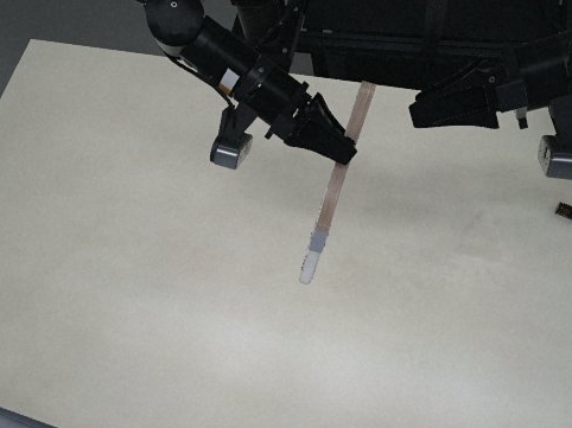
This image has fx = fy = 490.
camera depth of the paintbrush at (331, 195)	55.3 cm.
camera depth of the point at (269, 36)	88.1 cm.
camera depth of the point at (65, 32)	207.9 cm.
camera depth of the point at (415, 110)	43.6 cm.
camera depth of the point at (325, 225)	54.0 cm.
